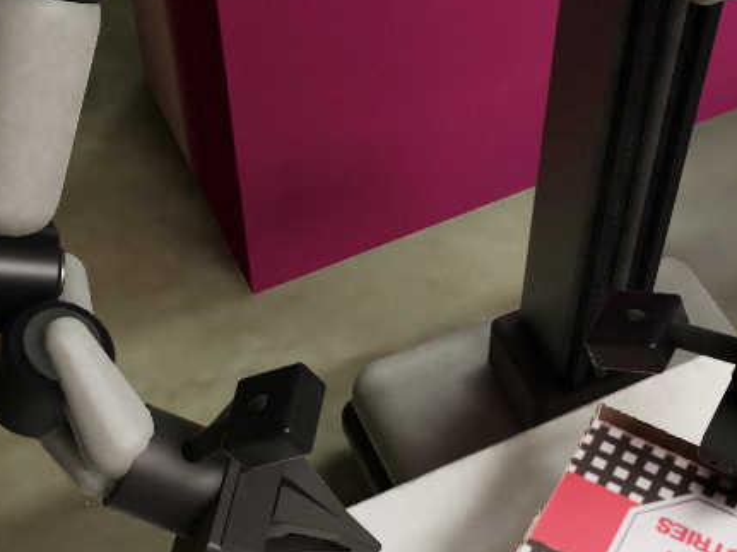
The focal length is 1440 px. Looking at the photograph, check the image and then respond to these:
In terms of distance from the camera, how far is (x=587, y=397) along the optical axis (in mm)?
1629

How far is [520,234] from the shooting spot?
2.110 m

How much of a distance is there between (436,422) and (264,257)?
43.5cm

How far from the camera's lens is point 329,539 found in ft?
2.498

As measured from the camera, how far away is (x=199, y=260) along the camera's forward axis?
2.084 m

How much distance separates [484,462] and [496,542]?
0.182 feet

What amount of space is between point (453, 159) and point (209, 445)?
1358 millimetres

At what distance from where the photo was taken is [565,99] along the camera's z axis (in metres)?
1.341

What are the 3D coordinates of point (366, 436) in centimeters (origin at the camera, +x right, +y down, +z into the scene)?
(-0.2, 19.7, 176.8)

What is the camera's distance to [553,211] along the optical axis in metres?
1.455

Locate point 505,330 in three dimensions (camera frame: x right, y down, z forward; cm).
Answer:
(15.7, 6.3, 165.3)

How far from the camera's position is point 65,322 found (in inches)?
28.19

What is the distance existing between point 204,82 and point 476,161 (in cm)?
42.3

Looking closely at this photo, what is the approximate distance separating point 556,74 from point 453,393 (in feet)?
1.617

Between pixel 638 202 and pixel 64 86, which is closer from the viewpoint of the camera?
pixel 64 86

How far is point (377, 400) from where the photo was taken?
1.704 m

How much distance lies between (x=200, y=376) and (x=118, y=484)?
4.057ft

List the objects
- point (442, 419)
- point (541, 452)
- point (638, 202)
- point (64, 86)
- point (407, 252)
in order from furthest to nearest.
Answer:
point (407, 252) → point (442, 419) → point (638, 202) → point (541, 452) → point (64, 86)

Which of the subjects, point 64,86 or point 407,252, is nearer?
point 64,86

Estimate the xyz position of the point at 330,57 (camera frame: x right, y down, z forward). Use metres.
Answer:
(-0.046, -0.267, 1.767)

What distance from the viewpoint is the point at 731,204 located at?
214.4 cm

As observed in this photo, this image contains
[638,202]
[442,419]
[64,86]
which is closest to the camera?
[64,86]
